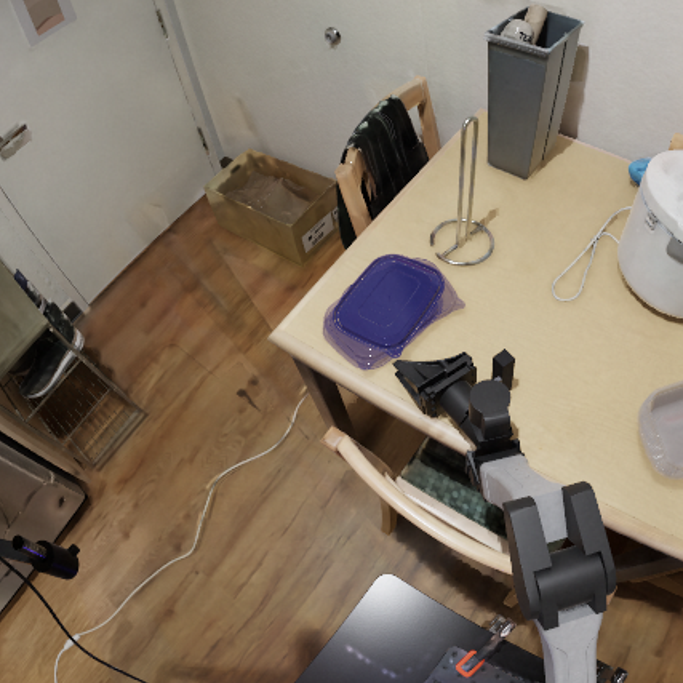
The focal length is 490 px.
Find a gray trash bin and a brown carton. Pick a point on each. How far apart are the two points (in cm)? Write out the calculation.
Gray trash bin: pixel (515, 144), depth ≈ 106.7 cm
Brown carton: pixel (263, 199), depth ≈ 206.2 cm
Offset in the image plane ≈ 84.1 cm
Depth offset = 206.2 - 106.7 = 99.5 cm
Distance = √(offset in the image plane² + depth offset²) = √(84.1² + 99.5²) = 130.3 cm
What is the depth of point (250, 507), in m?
1.44
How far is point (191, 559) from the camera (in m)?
1.33
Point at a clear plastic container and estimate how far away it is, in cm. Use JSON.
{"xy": [682, 431], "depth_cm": 68.7}
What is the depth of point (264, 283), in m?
2.01
